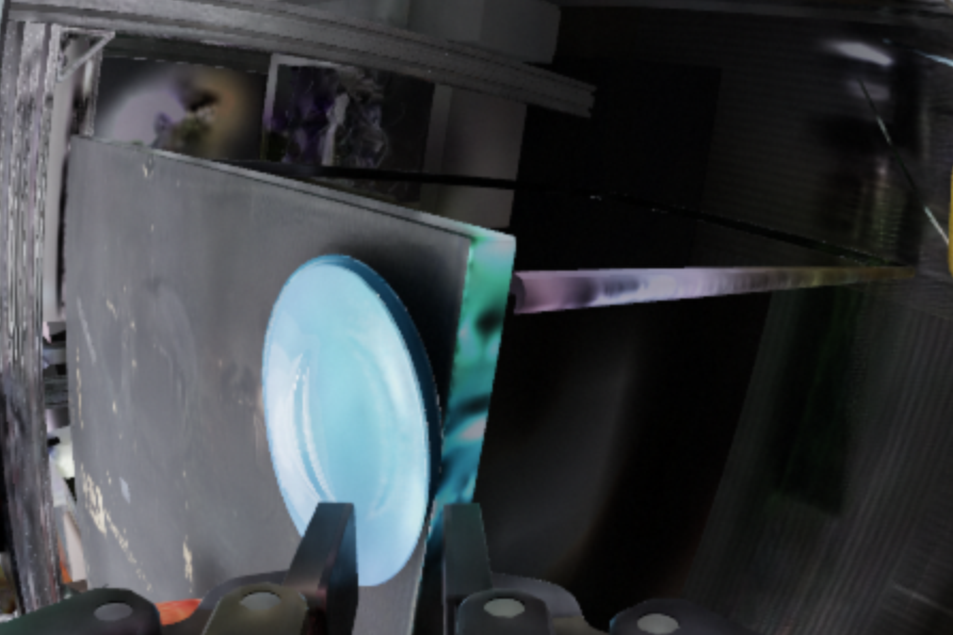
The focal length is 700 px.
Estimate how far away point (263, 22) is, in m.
0.631
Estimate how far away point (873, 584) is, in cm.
73.4
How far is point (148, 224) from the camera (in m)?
0.373
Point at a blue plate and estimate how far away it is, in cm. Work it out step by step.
Location: (325, 442)
Edges: (314, 266), (378, 583)
Apparent size = sqrt((378 - 314)^2 + (583 - 266)^2) = 323 px
Actual size ≈ 9.6 cm
Depth = focal length * actual size / apparent size = 700 * 9.6 / 323 = 20.8 cm
